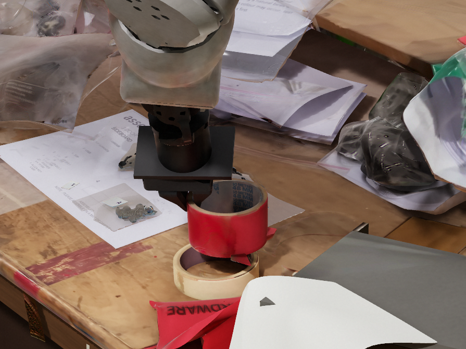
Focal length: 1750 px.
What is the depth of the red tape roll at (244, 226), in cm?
190.5
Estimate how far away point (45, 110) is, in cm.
224.9
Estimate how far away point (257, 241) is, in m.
1.878
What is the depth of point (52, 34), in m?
2.491
